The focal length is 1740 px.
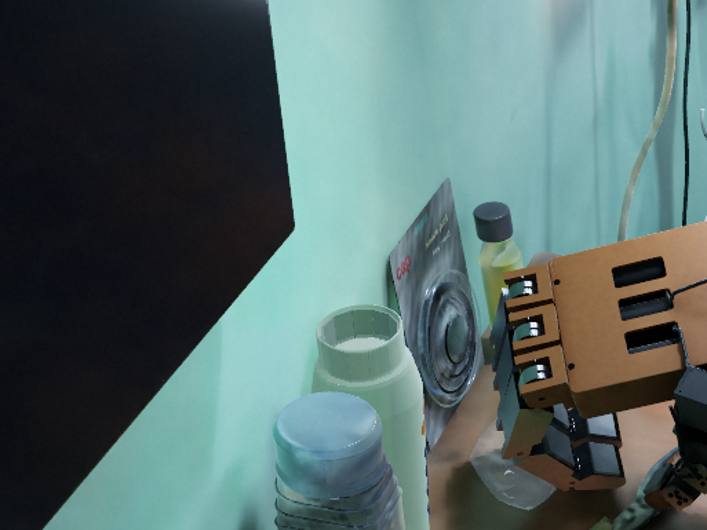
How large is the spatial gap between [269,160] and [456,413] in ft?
1.595

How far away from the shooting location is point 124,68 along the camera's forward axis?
0.818 m

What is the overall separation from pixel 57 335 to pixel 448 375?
0.606 meters

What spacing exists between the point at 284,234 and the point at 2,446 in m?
0.285

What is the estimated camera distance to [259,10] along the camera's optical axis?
938 mm

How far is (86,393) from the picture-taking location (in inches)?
32.63

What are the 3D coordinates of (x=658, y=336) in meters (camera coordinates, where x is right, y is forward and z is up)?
(0.214, 1.219, -0.050)

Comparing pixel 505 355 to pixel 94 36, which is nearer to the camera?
pixel 94 36

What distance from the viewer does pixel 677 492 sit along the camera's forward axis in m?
1.217

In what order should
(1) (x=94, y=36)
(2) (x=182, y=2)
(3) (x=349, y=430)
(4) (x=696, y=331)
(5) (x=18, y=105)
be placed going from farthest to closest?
(4) (x=696, y=331)
(3) (x=349, y=430)
(2) (x=182, y=2)
(1) (x=94, y=36)
(5) (x=18, y=105)

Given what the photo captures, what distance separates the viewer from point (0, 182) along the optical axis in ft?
2.421

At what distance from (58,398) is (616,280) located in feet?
1.742

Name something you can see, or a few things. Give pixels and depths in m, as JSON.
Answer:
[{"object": "tall grey container", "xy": [364, 526], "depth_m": 1.086}]

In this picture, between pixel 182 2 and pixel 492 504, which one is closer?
pixel 182 2

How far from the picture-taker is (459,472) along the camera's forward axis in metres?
1.345

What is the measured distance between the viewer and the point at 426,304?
1.344 meters

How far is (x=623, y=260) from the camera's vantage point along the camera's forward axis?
1225 mm

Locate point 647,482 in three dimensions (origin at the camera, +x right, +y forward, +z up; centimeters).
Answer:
(22.1, 130.5, -16.4)
